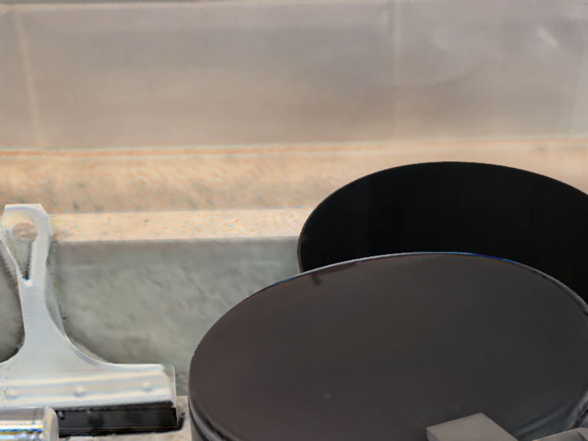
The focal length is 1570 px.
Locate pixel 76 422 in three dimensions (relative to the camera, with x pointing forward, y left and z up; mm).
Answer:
(894, 124, -115)

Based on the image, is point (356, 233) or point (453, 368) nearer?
point (453, 368)

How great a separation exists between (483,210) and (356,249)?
0.228 feet

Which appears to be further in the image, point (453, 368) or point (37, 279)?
point (37, 279)

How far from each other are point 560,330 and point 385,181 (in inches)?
7.96

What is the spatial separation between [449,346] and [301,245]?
0.160m

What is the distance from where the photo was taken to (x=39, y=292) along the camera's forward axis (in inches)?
33.58

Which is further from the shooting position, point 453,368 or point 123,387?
point 123,387

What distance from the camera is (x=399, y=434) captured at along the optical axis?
57.1 centimetres

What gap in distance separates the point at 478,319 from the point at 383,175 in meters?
0.185

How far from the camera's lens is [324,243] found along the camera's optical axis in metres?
0.795

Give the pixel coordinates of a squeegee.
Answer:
(61, 370)

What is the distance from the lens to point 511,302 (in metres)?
0.635

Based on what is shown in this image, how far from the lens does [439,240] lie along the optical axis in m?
0.833

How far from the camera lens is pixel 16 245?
836 mm

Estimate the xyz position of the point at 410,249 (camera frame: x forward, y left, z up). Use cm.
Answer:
(83.5, -6.2, -1.5)

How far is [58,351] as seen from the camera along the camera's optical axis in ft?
2.868

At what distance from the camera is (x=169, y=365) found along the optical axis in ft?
2.886
